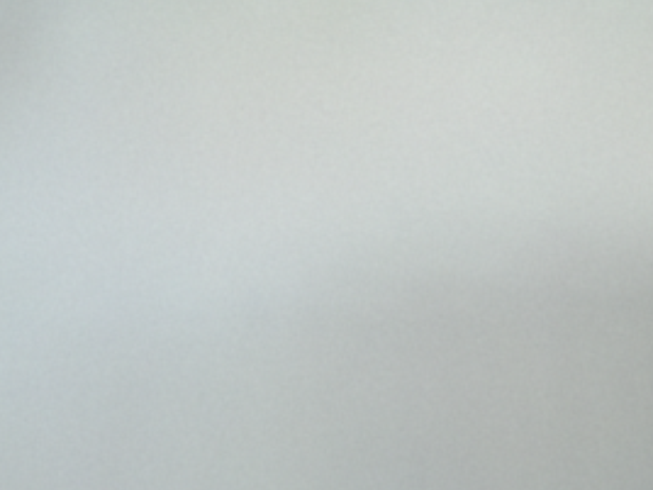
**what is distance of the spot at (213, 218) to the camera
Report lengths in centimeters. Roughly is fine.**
The depth is 9cm.

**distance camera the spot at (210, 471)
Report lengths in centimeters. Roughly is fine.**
The spot at (210, 471) sits about 9cm away.

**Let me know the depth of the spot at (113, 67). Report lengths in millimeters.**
That's 98mm.

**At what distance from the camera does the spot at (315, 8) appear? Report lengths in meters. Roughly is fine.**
Approximately 0.10m.

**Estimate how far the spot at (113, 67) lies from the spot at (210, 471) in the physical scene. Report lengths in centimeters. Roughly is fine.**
Somewhere around 2cm.

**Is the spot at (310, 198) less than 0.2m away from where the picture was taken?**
Yes.

